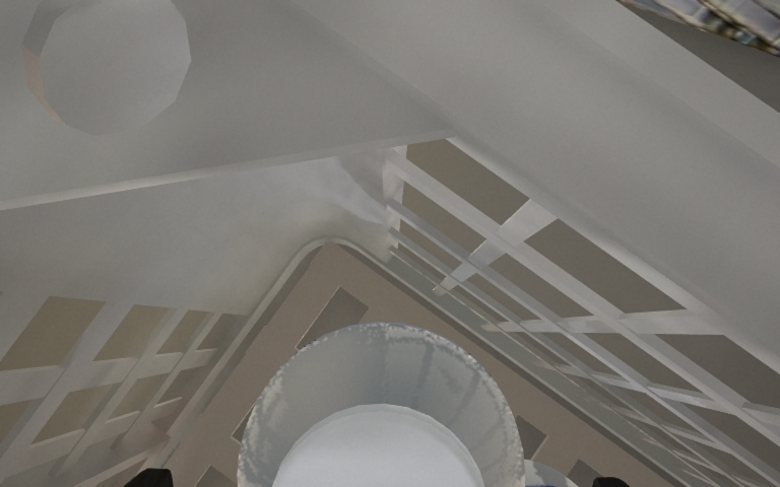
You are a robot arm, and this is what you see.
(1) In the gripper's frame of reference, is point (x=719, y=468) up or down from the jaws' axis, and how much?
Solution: down: 50 mm
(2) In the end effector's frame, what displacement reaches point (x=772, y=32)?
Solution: right: 116 mm, up: 1 mm, forward: 203 mm
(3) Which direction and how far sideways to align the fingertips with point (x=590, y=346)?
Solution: right: 32 mm
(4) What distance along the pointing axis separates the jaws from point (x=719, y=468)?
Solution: 63 mm
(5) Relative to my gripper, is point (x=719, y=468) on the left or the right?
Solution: right
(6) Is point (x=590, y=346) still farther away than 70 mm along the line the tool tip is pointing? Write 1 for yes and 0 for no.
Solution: 0
